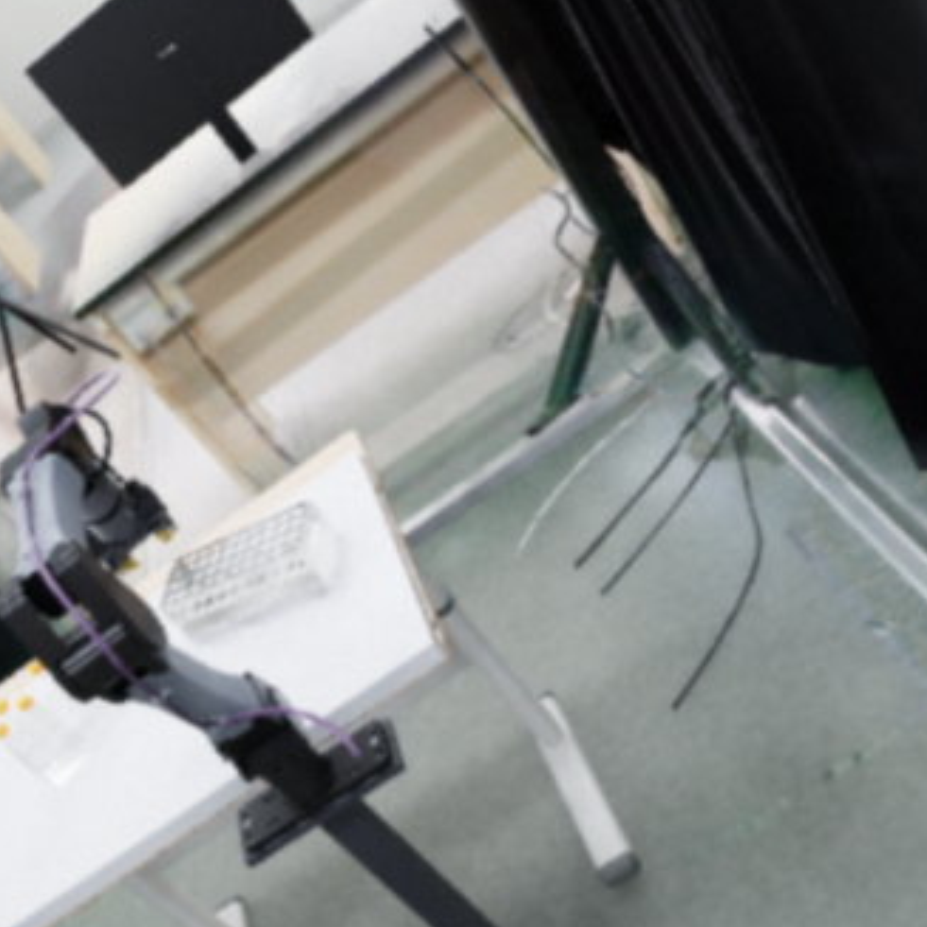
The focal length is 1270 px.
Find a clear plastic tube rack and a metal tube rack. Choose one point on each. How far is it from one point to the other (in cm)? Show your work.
Clear plastic tube rack: pixel (89, 724), depth ≈ 174.0 cm
Metal tube rack: pixel (222, 610), depth ≈ 176.1 cm
Difference across the image ≈ 23.7 cm
Depth difference = 176.1 − 174.0 = 2.1 cm
Total distance = √(difference across the image² + depth difference²) = √(23.7² + 2.1²) = 23.8 cm
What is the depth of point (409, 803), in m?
2.331
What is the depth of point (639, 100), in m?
2.070
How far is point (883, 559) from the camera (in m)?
2.051
